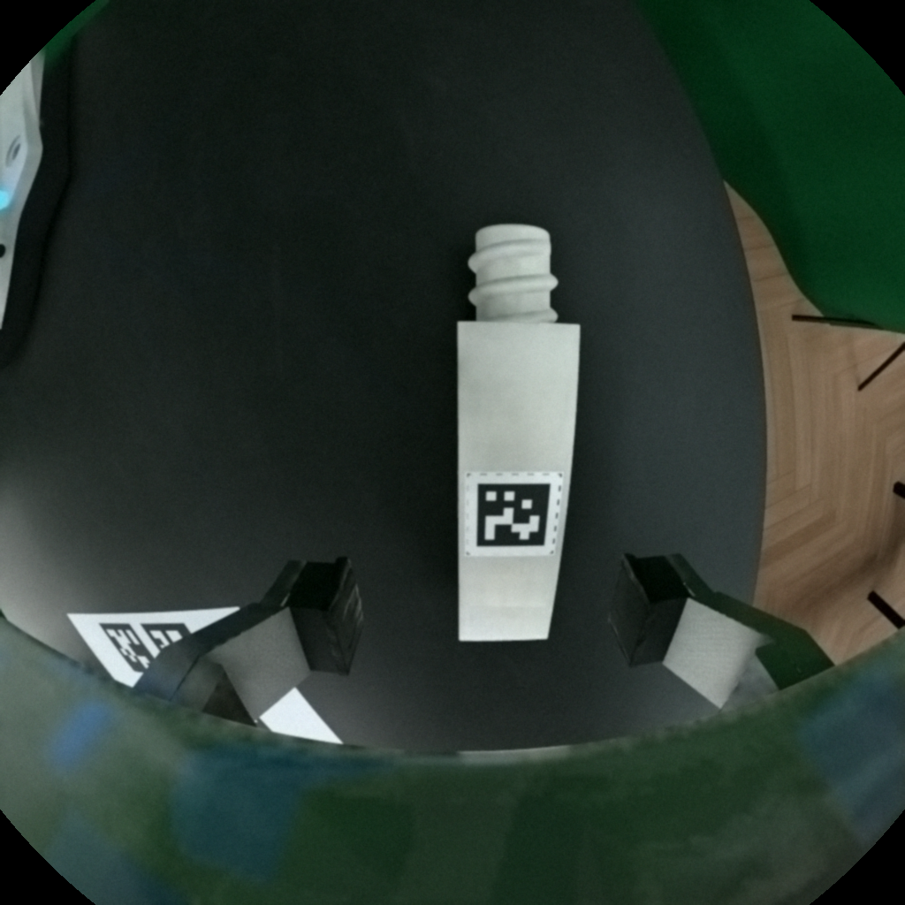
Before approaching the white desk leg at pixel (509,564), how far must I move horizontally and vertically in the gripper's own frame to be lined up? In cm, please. You'd move 0.8 centimetres to the right and 1.2 centimetres down.
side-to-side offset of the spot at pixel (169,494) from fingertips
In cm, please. 13.5 centimetres to the left, approximately.
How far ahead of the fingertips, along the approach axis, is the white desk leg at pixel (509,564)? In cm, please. Approximately 2.9 centimetres.
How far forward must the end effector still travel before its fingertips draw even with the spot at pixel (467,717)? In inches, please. Approx. 2.4 inches.
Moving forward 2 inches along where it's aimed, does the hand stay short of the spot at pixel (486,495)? no
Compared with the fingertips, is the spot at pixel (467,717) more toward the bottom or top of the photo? The spot at pixel (467,717) is closer to the bottom edge than the fingertips.
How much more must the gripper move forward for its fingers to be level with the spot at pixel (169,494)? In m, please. 0.060 metres.
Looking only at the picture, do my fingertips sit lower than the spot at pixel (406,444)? Yes.
